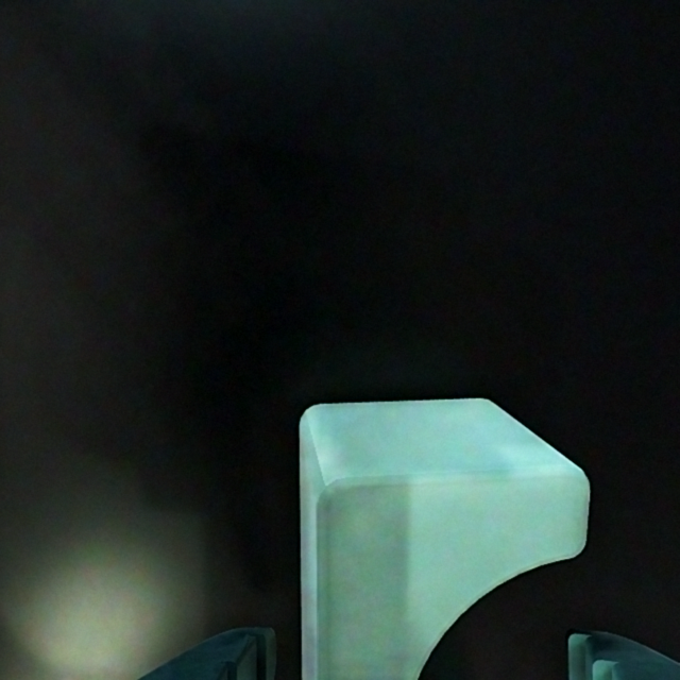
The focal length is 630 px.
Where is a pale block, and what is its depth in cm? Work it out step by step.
Position in the image: (396, 536)
Endpoints: (300, 540), (586, 537)
Size in the image = √((586 - 300)² + (540 - 537)²) = 286 px
Physical size ≈ 3.1 cm
Distance from the camera = focal length × physical size / size in the image = 630 × 3.1 / 286 = 6.8 cm
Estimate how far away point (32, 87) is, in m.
0.078
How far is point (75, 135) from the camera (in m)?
0.079
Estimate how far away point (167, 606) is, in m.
0.092
